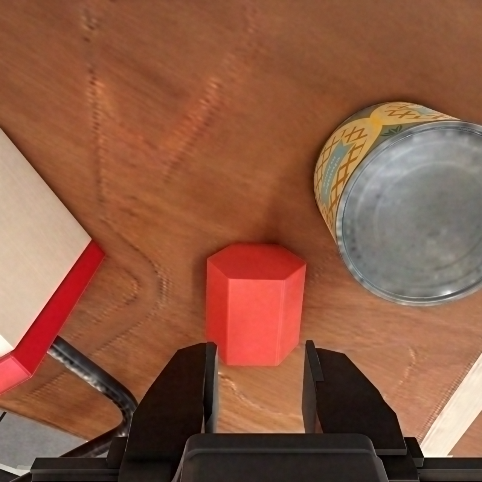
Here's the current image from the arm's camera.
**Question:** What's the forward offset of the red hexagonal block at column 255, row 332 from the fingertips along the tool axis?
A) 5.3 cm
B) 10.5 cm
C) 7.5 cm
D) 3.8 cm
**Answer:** A)

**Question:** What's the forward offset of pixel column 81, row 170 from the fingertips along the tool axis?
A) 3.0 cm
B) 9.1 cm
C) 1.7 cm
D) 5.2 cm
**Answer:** B)

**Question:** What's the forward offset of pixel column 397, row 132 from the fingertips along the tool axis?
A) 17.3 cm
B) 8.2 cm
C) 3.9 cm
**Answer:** C)

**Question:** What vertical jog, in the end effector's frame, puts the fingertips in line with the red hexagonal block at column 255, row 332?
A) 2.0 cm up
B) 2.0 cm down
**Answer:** B)

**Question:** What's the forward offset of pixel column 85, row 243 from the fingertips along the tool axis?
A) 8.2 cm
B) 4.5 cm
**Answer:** A)

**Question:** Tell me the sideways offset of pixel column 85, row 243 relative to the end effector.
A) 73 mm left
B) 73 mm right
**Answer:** A)

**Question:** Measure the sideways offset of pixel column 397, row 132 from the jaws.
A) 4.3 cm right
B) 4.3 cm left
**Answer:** A)

